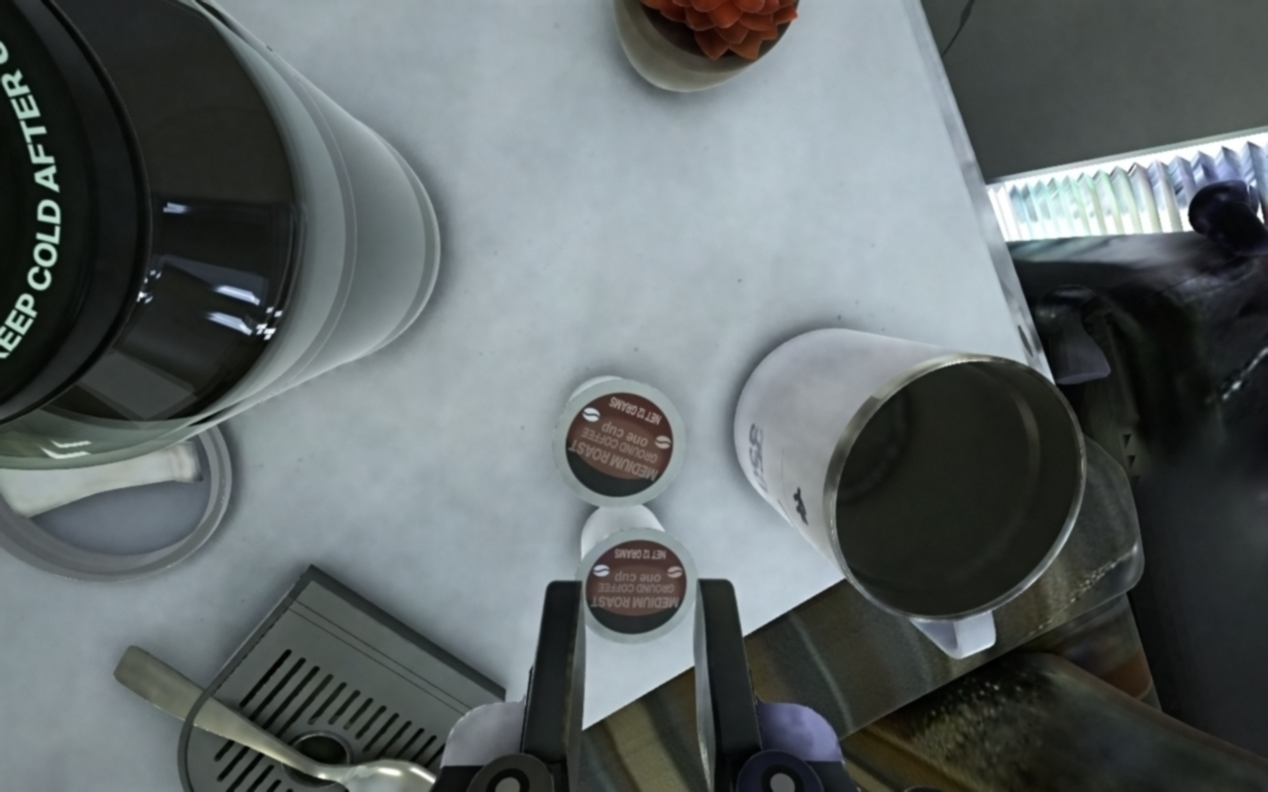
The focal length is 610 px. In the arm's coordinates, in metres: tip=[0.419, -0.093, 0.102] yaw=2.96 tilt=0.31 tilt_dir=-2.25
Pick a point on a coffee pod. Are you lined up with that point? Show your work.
Coffee pod: at (618, 453)
Spot straight below the gripper: (597, 467)
Gap right in the picture: about 0.008 m
Gap up in the picture: about 0.006 m
Picture right, in the arm's axes = (cos(yaw), sin(yaw)) = (cos(2.96), sin(2.96)) = (-0.984, 0.181)
Picture up, in the arm's axes = (-sin(yaw), cos(yaw)) = (-0.181, -0.984)
Move = gap right * picture right + gap up * picture up = 0.008 * (-0.984, 0.181) + 0.006 * (-0.181, -0.984) = (-0.009, -0.004) m
Goal = tip + move = (0.419, -0.093) + (-0.009, -0.004) = (0.410, -0.097) m
Distance to move = sqrt((-0.009)^2 + (-0.004)^2) = 0.010 m
Lined up (within 0.02 m)? 0.010 < 0.02, so yes
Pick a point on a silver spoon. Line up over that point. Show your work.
Silver spoon: at (376, 775)
Spot straight below the gripper: (597, 467)
Gap right in the picture: about -0.094 m
Gap up in the picture: about -0.138 m
Picture right, in the arm's axes = (cos(yaw), sin(yaw)) = (cos(2.96), sin(2.96)) = (-0.984, 0.181)
Picture up, in the arm's axes = (-sin(yaw), cos(yaw)) = (-0.181, -0.984)
Move = gap right * picture right + gap up * picture up = -0.094 * (-0.984, 0.181) + (-0.138) * (-0.181, -0.984) = (0.117, 0.119) m
Goal = tip + move = (0.419, -0.093) + (0.117, 0.119) = (0.536, 0.026) m
Distance to move = sqrt(0.117^2 + 0.119^2) = 0.167 m
Lined up already (within 0.02 m)? 0.167 >= 0.02, so no
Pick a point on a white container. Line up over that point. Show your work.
White container: at (913, 436)
Spot straight below the gripper: (597, 467)
Gap right in the picture: about 0.150 m
Gap up in the picture: about -0.003 m
Picture right, in the arm's axes = (cos(yaw), sin(yaw)) = (cos(2.96), sin(2.96)) = (-0.984, 0.181)
Picture up, in the arm's axes = (-sin(yaw), cos(yaw)) = (-0.181, -0.984)
Move = gap right * picture right + gap up * picture up = 0.150 * (-0.984, 0.181) + (-0.003) * (-0.181, -0.984) = (-0.147, 0.030) m
Goal = tip + move = (0.419, -0.093) + (-0.147, 0.030) = (0.272, -0.063) m
Distance to move = sqrt((-0.147)^2 + 0.030^2) = 0.150 m
Lined up already (within 0.02 m)? 0.150 >= 0.02, so no
